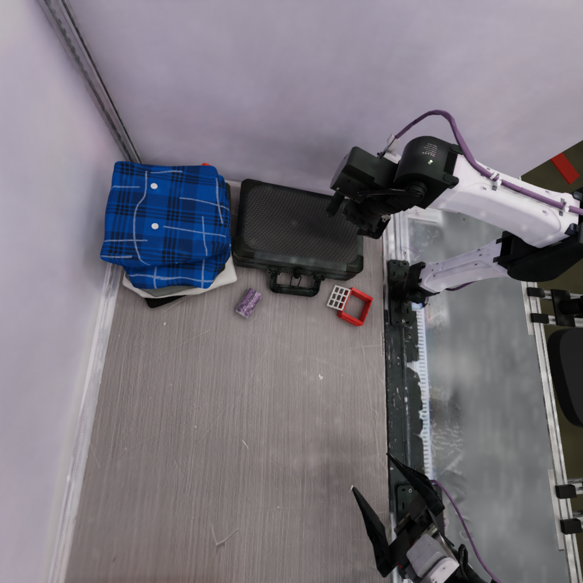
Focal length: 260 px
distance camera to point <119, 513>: 55.3 cm.
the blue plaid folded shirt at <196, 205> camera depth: 54.6 cm.
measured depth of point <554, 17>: 39.0 cm.
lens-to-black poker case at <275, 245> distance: 64.7 cm.
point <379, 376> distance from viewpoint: 74.0 cm.
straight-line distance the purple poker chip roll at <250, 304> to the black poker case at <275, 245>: 15.8 cm.
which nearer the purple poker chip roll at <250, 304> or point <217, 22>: Point <217, 22>.
